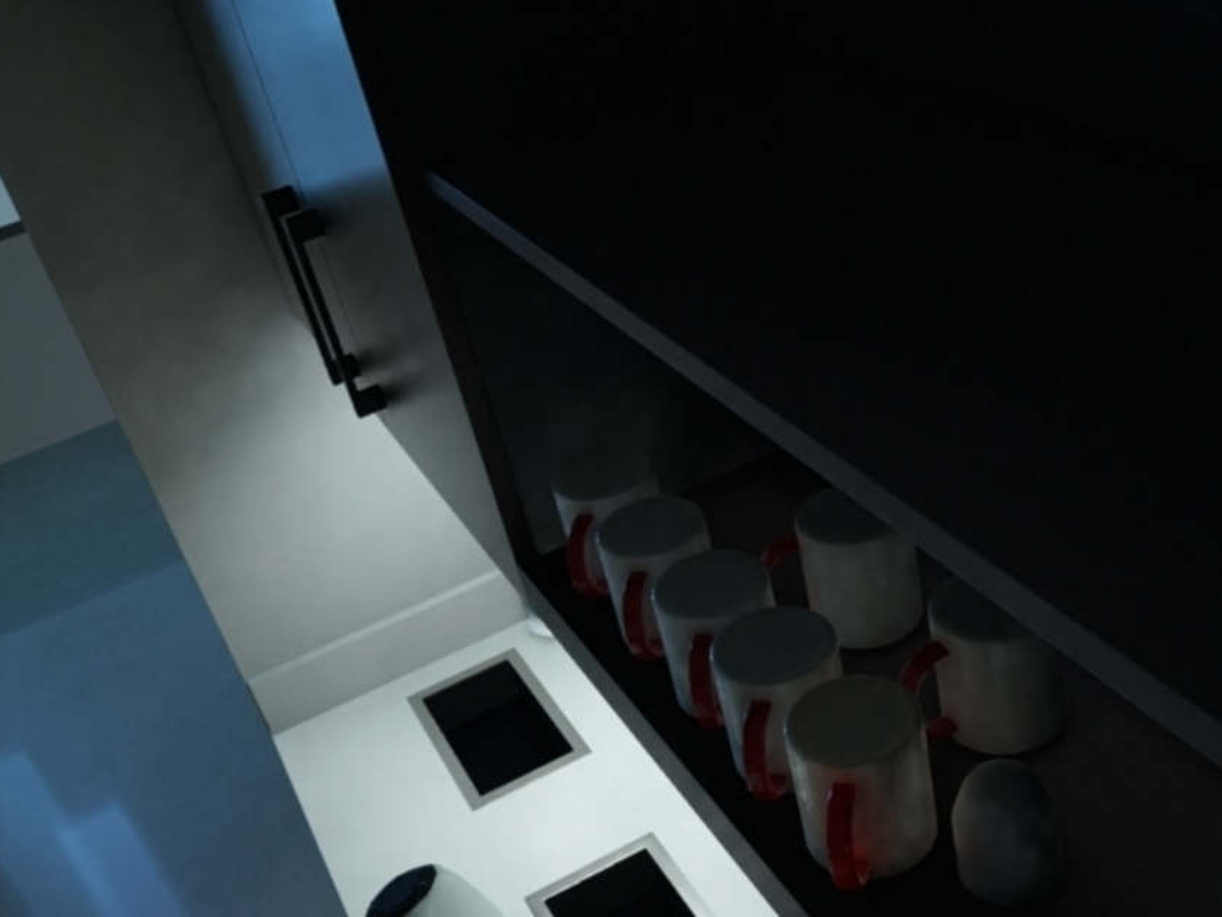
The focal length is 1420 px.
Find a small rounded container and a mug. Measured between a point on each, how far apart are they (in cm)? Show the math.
Small rounded container: at (990, 814), depth ≈ 79.3 cm
Mug: at (829, 739), depth ≈ 82.6 cm
Gap in the image plane ≈ 9.4 cm
Depth gap = 82.6 - 79.3 = 3.3 cm
Distance = √(gap in the image plane² + depth gap²) = √(9.4² + 3.3²) = 10.0 cm
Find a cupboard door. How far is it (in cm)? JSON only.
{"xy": [414, 387], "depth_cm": 131.2}
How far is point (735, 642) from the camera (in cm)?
91.8
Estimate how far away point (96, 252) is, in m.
1.791
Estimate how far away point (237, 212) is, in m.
1.847
